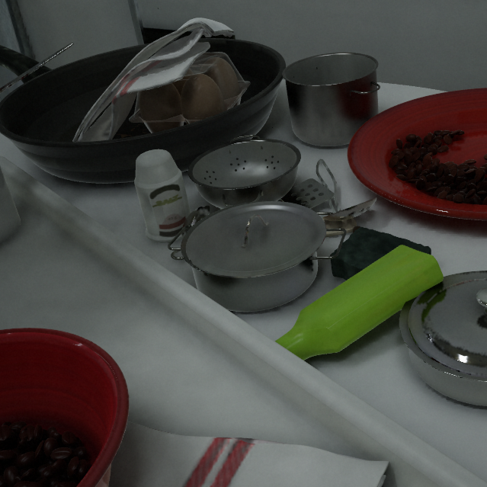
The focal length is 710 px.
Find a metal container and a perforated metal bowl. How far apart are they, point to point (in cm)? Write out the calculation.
Metal container: pixel (331, 80), depth ≈ 75.3 cm
Perforated metal bowl: pixel (266, 174), depth ≈ 64.4 cm
Difference in the image plane ≈ 12.8 cm
Depth difference = 75.3 - 64.4 = 10.9 cm
Distance = sqrt(difference in the image plane^2 + depth difference^2) = sqrt(12.8^2 + 10.9^2) = 16.8 cm
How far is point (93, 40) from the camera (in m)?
1.31
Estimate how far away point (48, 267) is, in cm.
56.6
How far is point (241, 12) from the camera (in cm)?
105.9
